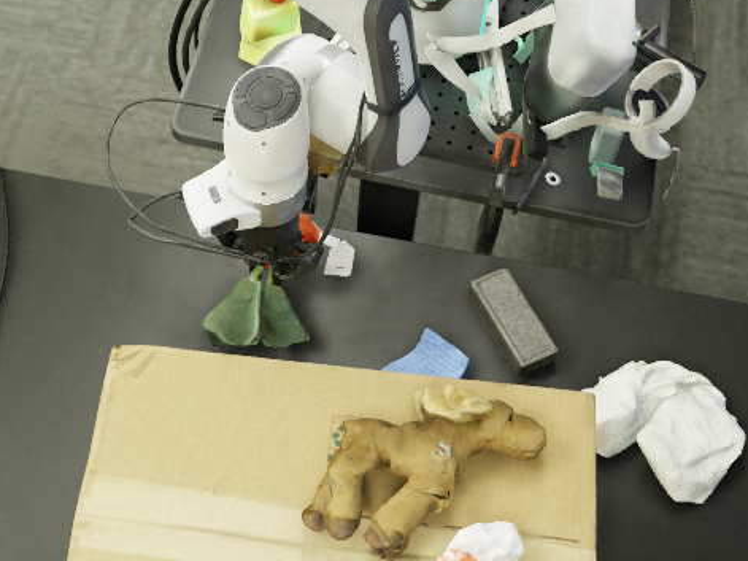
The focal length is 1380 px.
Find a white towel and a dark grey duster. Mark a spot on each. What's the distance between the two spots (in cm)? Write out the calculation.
White towel: pixel (656, 415), depth: about 153.2 cm
Dark grey duster: pixel (493, 307), depth: about 162.3 cm
Offset in the image plane: about 20.2 cm
Depth offset = 162.3 - 153.2 = 9.1 cm
Straight-line distance = sqrt(offset in the image plane^2 + depth offset^2) = sqrt(20.2^2 + 9.1^2) = 22.2 cm
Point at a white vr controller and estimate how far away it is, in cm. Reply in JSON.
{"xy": [685, 99], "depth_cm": 155.6}
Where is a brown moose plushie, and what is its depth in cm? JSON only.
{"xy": [462, 428], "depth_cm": 124.0}
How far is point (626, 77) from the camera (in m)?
1.786
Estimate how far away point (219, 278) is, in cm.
167.7
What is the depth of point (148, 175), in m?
2.641
